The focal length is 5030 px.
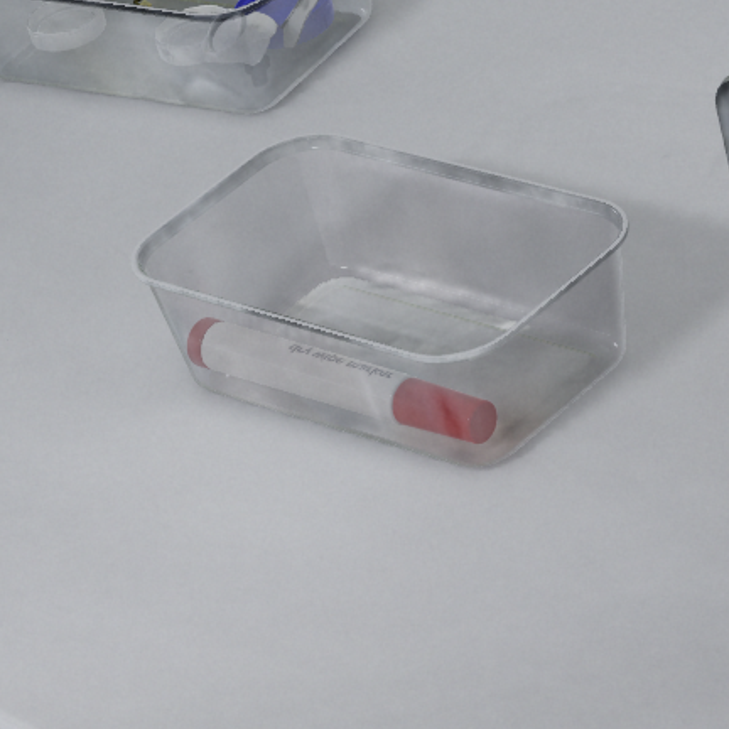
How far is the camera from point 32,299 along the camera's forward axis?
1884mm

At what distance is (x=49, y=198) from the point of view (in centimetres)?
194.7

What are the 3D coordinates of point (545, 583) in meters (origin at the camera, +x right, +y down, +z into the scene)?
(0.060, 0.072, 1.653)

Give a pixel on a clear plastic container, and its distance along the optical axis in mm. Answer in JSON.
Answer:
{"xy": [348, 292], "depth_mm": 1832}

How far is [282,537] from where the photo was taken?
1711mm

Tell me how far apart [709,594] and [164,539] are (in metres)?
0.21

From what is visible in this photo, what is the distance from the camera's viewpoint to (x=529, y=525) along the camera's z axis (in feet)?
5.52

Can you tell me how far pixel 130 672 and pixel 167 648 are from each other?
0.61 inches

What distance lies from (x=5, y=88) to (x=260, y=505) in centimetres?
35.8

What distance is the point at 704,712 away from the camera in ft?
5.16

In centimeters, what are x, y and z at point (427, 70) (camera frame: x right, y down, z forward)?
(2.5, -11.5, 196.7)

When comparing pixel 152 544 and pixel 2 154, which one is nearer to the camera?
pixel 152 544

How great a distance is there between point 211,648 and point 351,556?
61mm

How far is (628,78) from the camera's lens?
192.6cm

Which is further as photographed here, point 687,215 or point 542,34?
point 542,34

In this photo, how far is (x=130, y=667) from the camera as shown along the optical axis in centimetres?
166.6

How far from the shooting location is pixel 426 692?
1616 mm
